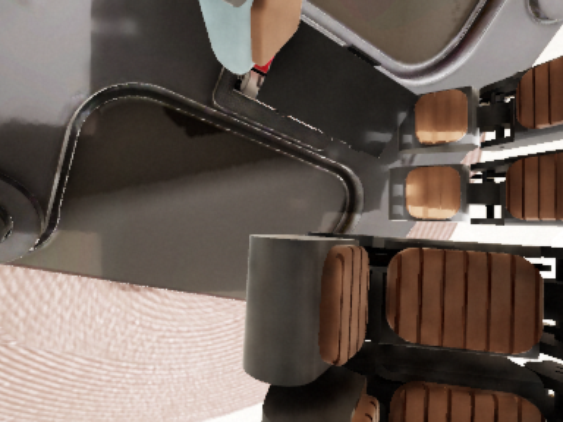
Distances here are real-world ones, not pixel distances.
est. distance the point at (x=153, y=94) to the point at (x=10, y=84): 2in
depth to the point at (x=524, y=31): 7in
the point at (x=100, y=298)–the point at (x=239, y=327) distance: 4in
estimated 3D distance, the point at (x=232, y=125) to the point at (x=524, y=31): 6in
